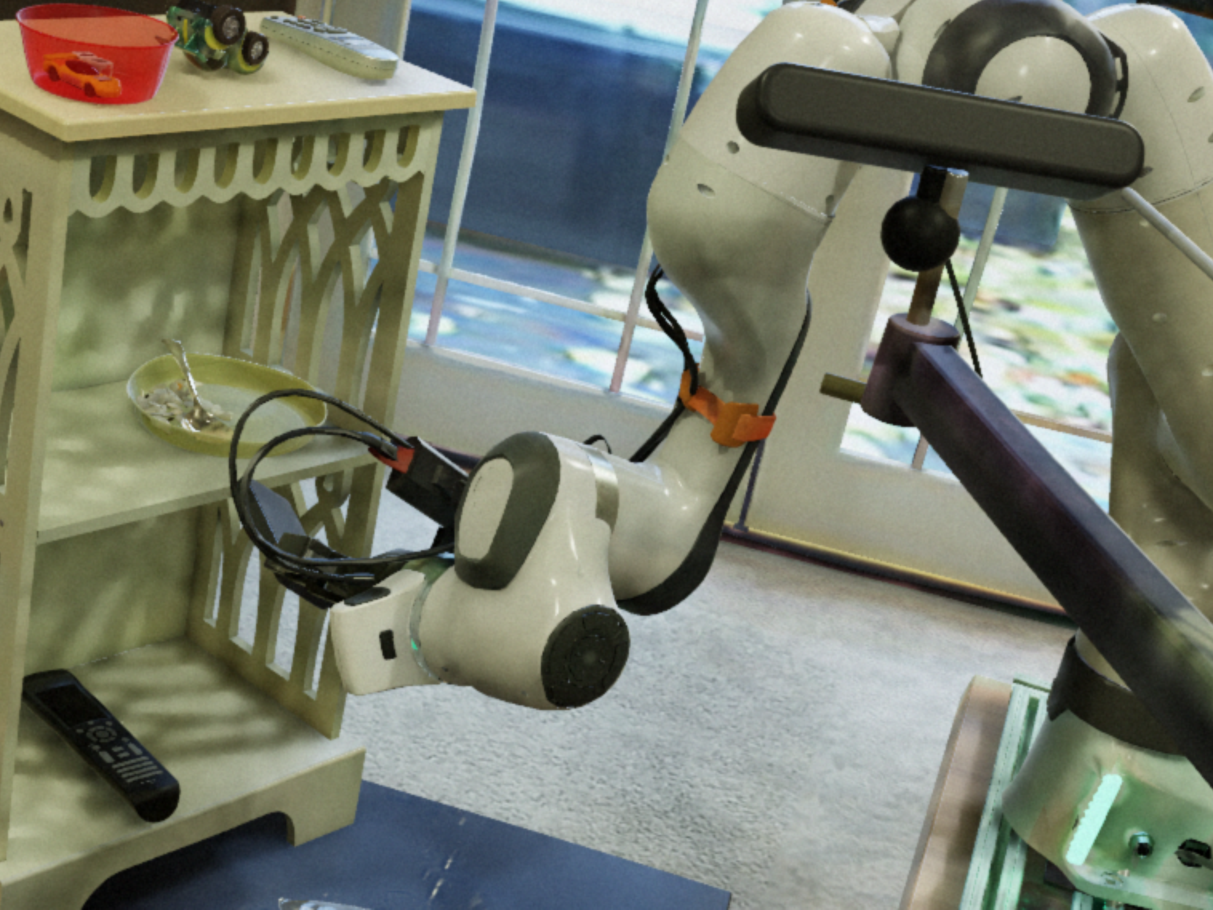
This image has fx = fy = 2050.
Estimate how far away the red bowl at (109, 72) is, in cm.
148.8
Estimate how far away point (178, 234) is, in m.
1.90
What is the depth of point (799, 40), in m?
1.23
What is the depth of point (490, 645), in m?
1.32
